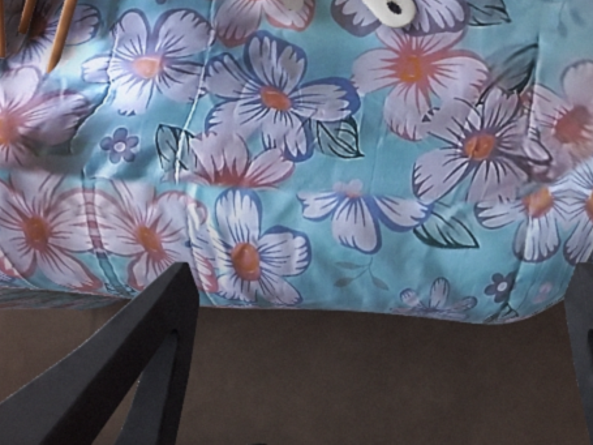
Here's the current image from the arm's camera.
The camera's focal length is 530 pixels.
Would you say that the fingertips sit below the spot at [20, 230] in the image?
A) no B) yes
B)
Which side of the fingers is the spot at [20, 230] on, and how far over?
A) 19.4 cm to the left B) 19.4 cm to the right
A)
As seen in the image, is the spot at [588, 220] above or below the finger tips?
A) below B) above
B)
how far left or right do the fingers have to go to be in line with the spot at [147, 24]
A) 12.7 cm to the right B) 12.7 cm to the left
B)
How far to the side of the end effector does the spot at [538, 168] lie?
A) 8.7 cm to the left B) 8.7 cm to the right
B)
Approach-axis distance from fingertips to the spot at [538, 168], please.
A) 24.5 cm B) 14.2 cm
B)
